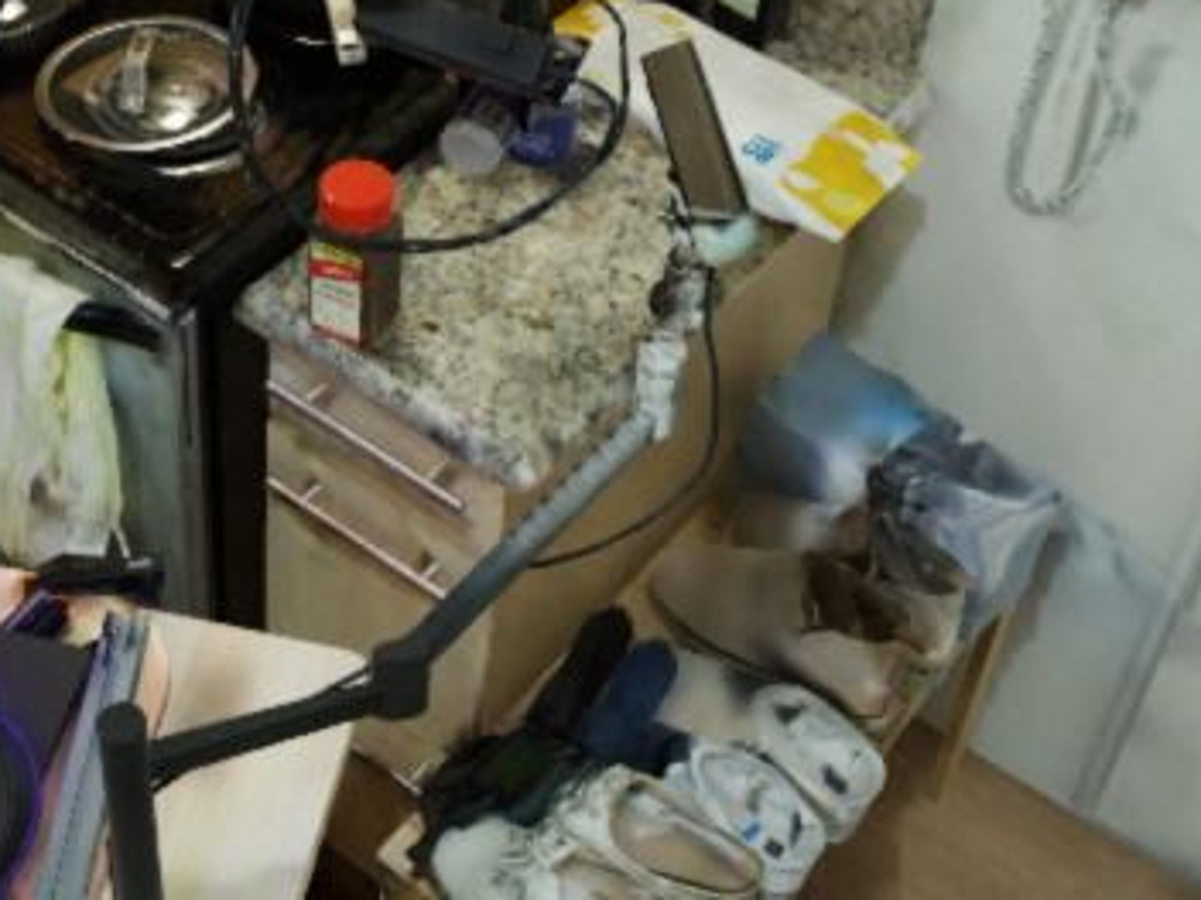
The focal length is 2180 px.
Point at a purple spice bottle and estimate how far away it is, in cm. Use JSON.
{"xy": [501, 118], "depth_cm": 159.7}
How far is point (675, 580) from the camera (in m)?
1.96
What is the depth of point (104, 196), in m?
1.70
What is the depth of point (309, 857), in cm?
145.4
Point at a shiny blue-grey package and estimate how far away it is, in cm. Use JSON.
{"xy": [822, 436], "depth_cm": 197.8}
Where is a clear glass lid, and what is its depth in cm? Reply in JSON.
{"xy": [128, 104], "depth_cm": 173.0}
